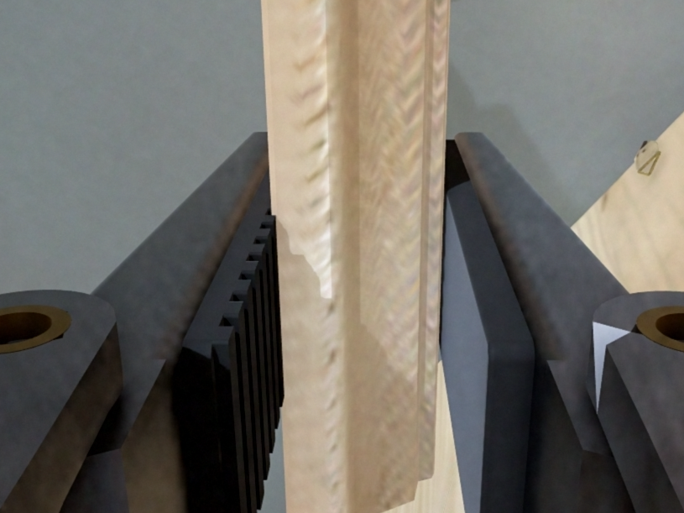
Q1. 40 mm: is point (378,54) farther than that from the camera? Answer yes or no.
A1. Yes

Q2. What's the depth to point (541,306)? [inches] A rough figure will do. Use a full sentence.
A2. From the lens, point (541,306) is about 2 in away.

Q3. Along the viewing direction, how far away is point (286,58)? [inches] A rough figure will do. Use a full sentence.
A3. The distance from the camera to point (286,58) is 3 in.

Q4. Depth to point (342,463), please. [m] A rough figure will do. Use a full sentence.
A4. From the viewpoint of this photo, point (342,463) is 0.09 m away.

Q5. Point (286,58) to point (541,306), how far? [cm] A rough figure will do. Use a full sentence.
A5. In the real scene, point (286,58) and point (541,306) are separated by 3 cm, point to point.

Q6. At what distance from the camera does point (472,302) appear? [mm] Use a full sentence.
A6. Relative to the camera, point (472,302) sits at a depth of 63 mm.

